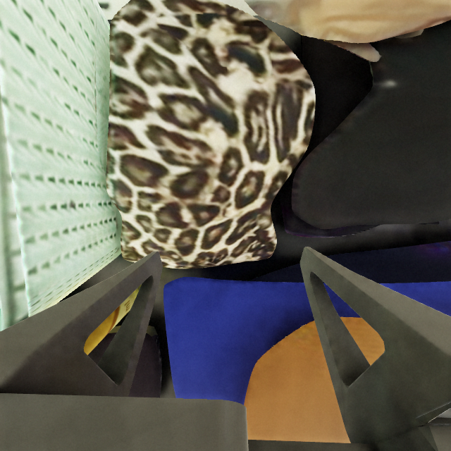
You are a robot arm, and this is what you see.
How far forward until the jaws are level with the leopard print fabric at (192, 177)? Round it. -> Roughly 5 cm ahead of the tips.
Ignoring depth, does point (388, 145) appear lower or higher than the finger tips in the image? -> Point (388, 145) is higher in the image.
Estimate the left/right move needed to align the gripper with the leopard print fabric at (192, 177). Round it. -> Something like 3 cm to the left.
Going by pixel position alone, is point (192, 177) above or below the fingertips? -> Point (192, 177) appears above the fingertips in the picture.
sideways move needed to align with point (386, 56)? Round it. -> Best guess: 9 cm to the right.
